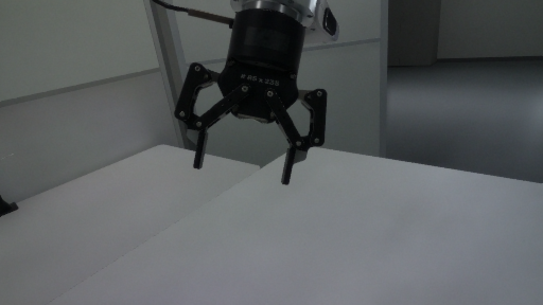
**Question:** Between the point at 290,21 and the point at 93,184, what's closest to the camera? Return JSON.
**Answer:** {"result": "point at 290,21"}

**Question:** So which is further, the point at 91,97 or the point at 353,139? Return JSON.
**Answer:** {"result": "point at 353,139"}

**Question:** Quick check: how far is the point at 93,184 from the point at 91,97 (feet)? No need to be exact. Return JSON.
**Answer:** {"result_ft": 1}

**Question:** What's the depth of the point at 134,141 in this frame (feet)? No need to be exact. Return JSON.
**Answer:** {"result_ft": 4}

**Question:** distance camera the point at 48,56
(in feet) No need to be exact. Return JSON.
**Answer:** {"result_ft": 4}

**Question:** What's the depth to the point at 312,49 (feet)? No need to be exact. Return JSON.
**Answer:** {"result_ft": 5}

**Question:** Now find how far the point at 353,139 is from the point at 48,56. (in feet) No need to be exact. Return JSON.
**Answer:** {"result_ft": 4}

